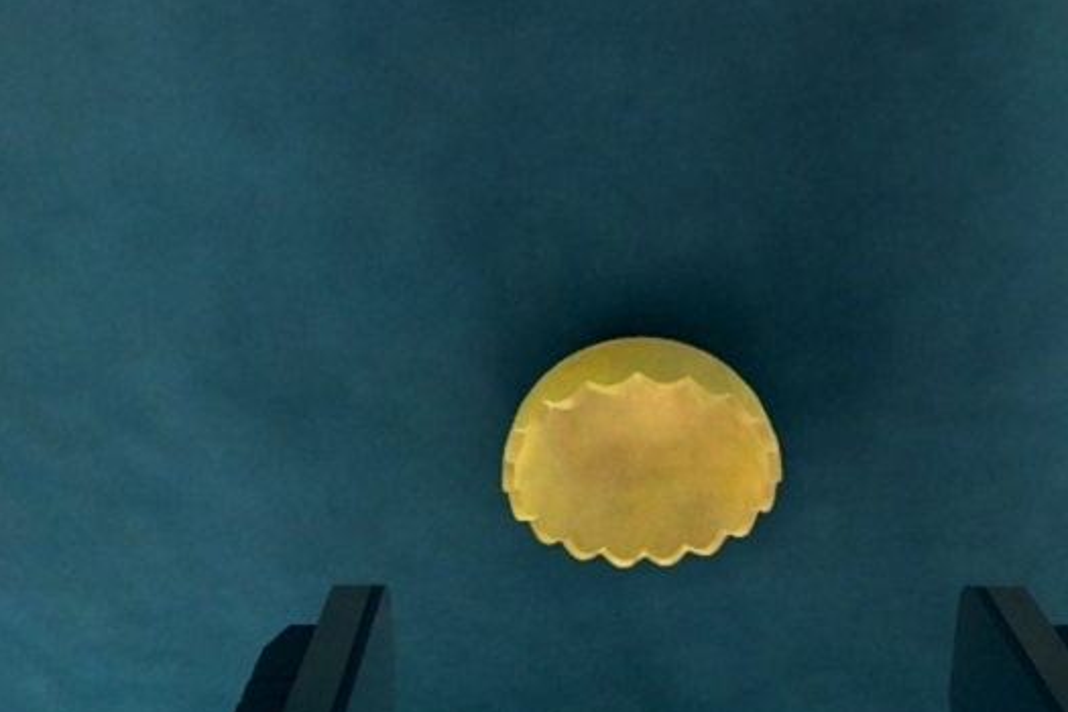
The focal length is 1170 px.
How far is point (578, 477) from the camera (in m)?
0.216
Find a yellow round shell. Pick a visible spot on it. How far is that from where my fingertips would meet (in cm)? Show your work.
Where the fingertips would meet: at (672, 637), depth ≈ 15.5 cm
Yellow round shell: at (631, 448), depth ≈ 21.8 cm
Ahead = object depth - fingertip depth = 21.8 - 15.5 = 6.3 cm
Right of the fingertips ≈ -0.3 cm
Down from the fingertips ≈ -1.7 cm
Distance = √(ahead² + right² + down²) = √(6.3² + (-0.3)² + (-1.7)²) = 6.5 cm
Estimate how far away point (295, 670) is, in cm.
13.6
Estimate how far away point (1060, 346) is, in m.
0.204
